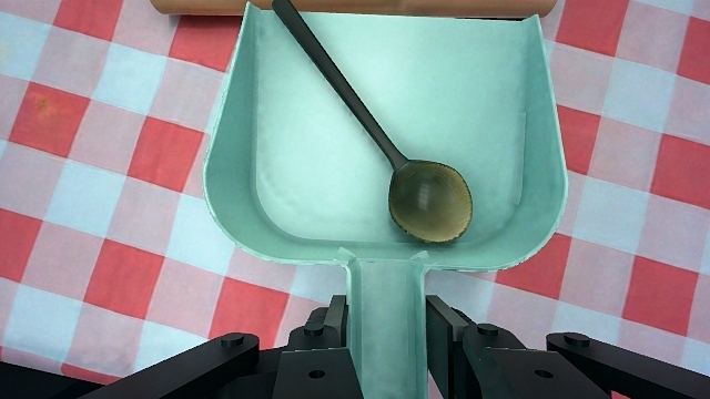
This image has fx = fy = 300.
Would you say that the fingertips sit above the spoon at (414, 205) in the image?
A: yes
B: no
B
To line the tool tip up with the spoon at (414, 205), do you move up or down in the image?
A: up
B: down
A
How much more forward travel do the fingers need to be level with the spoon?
1.8 cm
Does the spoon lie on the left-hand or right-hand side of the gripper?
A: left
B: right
B
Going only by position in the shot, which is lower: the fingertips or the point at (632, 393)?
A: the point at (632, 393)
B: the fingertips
A
